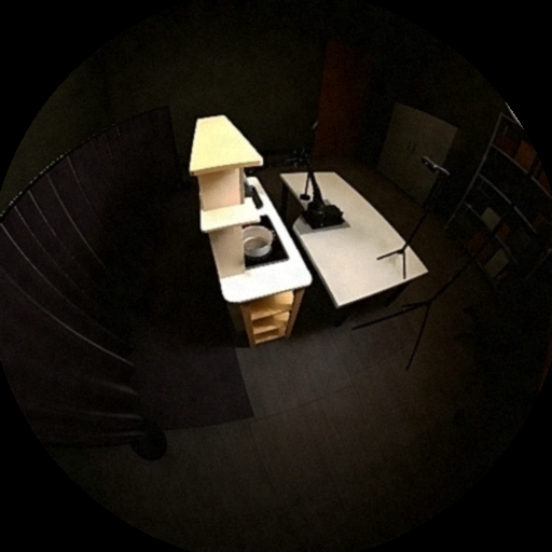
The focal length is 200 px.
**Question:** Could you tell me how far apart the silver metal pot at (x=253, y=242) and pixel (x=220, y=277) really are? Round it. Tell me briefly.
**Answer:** Close to 20 centimeters.

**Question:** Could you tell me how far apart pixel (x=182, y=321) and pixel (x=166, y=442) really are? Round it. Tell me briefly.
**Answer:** Close to 73 centimeters.

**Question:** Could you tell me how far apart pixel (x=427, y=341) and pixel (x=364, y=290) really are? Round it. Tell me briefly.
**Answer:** Close to 85 centimeters.

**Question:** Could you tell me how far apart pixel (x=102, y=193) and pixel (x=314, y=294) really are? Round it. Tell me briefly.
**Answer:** Close to 158 centimeters.

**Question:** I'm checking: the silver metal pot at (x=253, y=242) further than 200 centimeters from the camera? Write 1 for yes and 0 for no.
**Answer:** 0

